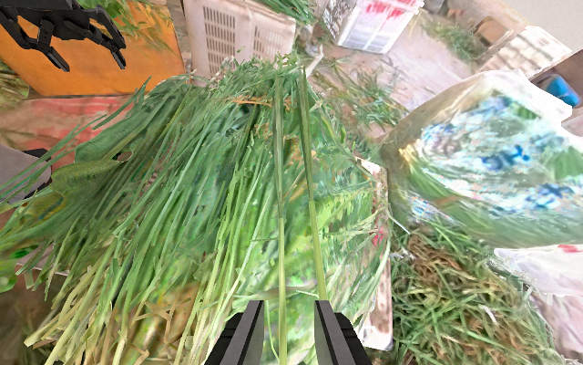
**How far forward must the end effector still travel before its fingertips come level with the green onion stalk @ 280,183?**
9.2 cm

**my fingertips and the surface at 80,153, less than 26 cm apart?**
No

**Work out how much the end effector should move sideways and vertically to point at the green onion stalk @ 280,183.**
Left 1.1 cm, then up 7.6 cm

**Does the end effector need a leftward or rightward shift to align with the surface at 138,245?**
Left

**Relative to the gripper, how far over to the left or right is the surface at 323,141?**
Right 5.1 cm

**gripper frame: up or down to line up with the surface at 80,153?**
Up

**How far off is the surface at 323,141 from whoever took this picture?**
27.3 cm

